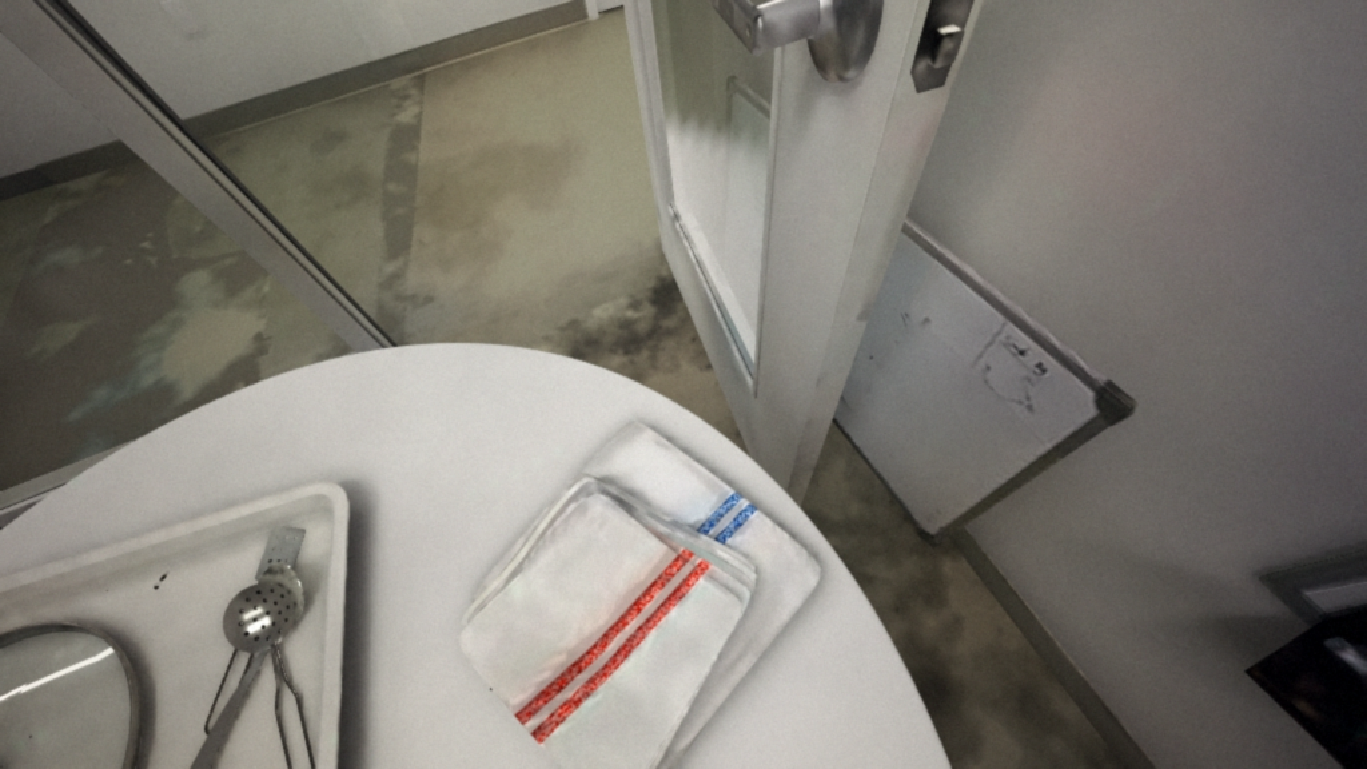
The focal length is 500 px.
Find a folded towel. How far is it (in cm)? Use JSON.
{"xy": [632, 586], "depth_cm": 35.1}
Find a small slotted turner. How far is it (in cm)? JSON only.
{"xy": [285, 553], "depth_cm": 41.9}
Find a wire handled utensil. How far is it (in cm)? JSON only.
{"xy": [238, 616], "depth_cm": 38.5}
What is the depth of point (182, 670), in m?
0.382
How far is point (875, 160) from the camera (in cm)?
35.0
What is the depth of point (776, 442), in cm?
89.0
